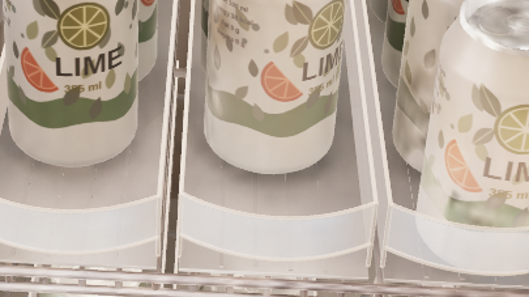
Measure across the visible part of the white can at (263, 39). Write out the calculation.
Actual size ≈ 6.5 cm
Edges: (207, 37), (343, 44)
Apparent size = √((343 - 207)² + (44 - 37)²) = 136 px
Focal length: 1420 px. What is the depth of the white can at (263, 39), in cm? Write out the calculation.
Distance from the camera = focal length × actual size / apparent size = 1420 × 6.5 / 136 = 67.9 cm
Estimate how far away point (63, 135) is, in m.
0.693
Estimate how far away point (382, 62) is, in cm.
77.3
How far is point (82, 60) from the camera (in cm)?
66.9
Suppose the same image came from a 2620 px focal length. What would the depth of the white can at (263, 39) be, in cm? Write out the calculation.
Distance from the camera = focal length × actual size / apparent size = 2620 × 6.5 / 136 = 125.2 cm
